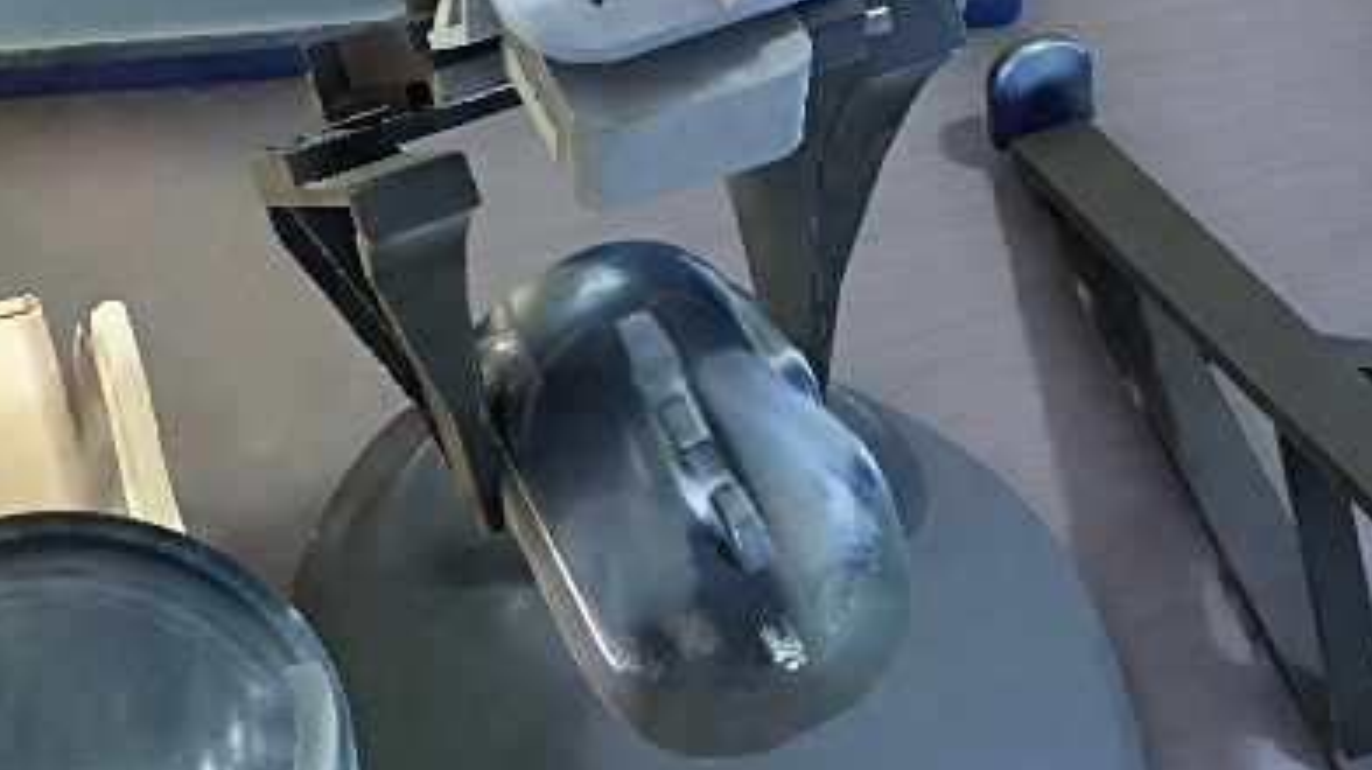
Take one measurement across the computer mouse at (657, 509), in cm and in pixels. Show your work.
Physical span ≈ 6.5 cm
Endpoints: (532, 572), (837, 420)
Apparent span = √((837 - 532)² + (572 - 420)²) = 341 px
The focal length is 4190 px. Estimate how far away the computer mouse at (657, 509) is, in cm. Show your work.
Depth = focal length × physical span / apparent span = 4190 × 6.5 / 341 = 79.9 cm
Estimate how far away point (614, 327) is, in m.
0.811
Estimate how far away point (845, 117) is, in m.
0.763
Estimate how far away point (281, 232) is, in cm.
81.2
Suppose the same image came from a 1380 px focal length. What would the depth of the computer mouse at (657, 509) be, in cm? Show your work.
Depth = focal length × physical span / apparent span = 1380 × 6.5 / 341 = 26.3 cm
